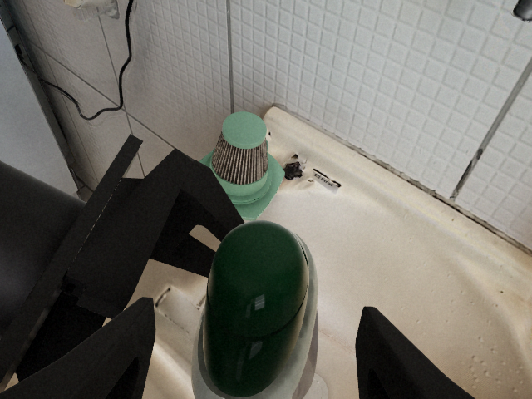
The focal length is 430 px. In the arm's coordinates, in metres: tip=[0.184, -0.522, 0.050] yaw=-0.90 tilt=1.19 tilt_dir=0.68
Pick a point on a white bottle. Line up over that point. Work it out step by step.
White bottle: at (273, 302)
Going straight down, the gripper lands at: (255, 336)
Error right in the picture ≈ 0.005 m
Error up in the picture ≈ 0.006 m
Picture right, in the arm's axes = (cos(yaw), sin(yaw)) = (cos(-0.90), sin(-0.90)) = (0.622, -0.783)
Picture up, in the arm's axes = (-sin(yaw), cos(yaw)) = (0.783, 0.622)
Move = error right × picture right + error up × picture up = 0.005 × (0.622, -0.783) + 0.006 × (0.783, 0.622) = (0.008, 0.000) m
Target = tip + move = (0.184, -0.522) + (0.008, 0.000) = (0.192, -0.522) m
Length of the move = √(0.008² + 0.000²) = 0.008 m
Lined up already (within 0.02 m)? 0.008 < 0.02, so yes
